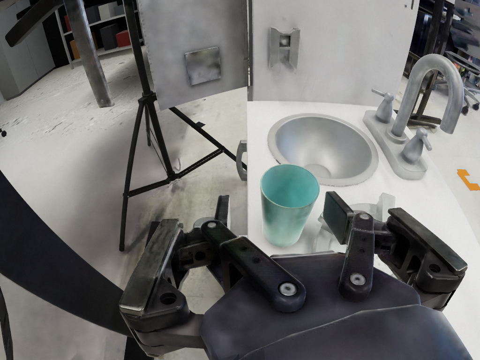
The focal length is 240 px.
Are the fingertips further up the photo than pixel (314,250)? Yes.
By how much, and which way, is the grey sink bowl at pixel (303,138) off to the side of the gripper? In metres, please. Right by 0.083 m.
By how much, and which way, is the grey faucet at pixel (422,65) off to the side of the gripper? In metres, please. Right by 0.202 m.
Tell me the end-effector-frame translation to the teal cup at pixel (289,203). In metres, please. Right by 0.023 m, down by 0.027 m, forward by 0.049 m.
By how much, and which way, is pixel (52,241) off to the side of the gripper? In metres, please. Left by 0.249 m.
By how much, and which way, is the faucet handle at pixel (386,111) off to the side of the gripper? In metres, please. Right by 0.213 m.
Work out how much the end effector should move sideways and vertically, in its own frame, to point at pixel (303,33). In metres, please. Right by 0.078 m, up by 0.180 m.
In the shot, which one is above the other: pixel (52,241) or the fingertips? The fingertips.
